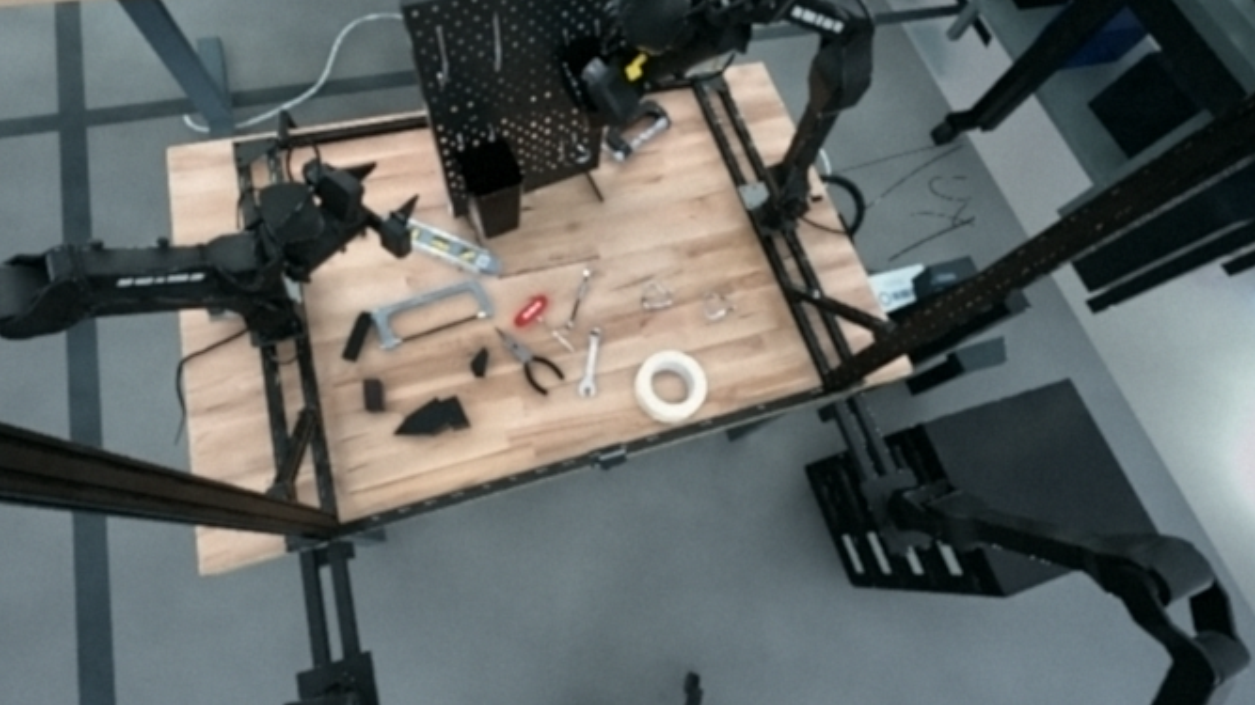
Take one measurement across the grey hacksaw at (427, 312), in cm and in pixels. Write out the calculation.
True size ≈ 24.5 cm
Edges: (346, 340), (485, 294)
Size in the image = √((485 − 346)² + (340 − 294)²) = 146 px
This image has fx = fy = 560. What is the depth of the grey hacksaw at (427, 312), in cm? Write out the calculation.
Distance = focal length × true size ÷ size in the image = 560 × 24.5 ÷ 146 = 94.0 cm
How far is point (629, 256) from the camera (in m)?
1.073
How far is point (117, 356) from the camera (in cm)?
162.5
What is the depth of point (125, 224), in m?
1.762
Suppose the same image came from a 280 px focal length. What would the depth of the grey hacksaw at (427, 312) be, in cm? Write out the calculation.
Distance = focal length × true size ÷ size in the image = 280 × 24.5 ÷ 146 = 47.0 cm
